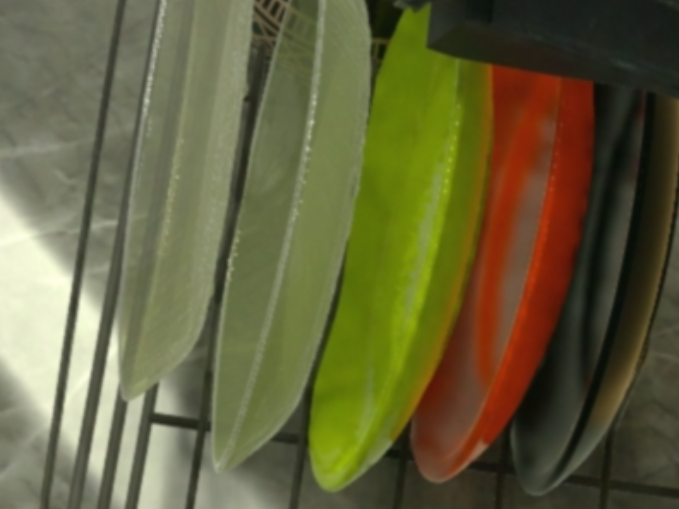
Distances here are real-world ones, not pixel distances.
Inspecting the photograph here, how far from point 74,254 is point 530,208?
0.508ft

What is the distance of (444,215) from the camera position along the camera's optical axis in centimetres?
73.4

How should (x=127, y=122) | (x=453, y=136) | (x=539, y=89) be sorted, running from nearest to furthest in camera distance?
(x=453, y=136)
(x=539, y=89)
(x=127, y=122)

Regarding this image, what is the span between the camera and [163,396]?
0.875 meters

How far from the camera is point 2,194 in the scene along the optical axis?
89.7 cm

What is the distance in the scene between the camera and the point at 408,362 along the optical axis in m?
0.743

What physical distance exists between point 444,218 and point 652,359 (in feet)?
0.579

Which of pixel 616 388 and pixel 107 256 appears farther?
pixel 107 256

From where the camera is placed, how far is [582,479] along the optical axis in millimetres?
848

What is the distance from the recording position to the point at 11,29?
0.919m

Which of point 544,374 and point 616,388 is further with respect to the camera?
point 544,374

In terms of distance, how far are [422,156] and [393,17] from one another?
0.046 metres

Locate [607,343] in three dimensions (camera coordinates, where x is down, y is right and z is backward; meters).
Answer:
(0.023, 0.070, -0.750)

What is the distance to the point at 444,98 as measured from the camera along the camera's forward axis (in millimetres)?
826

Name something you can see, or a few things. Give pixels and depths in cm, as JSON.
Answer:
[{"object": "pale green plate", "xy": [316, 69], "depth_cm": 74.9}]

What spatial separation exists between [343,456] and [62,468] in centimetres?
10.0

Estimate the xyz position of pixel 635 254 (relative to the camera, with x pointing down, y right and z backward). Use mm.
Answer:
(0, 77, -746)

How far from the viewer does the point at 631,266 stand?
0.745 metres
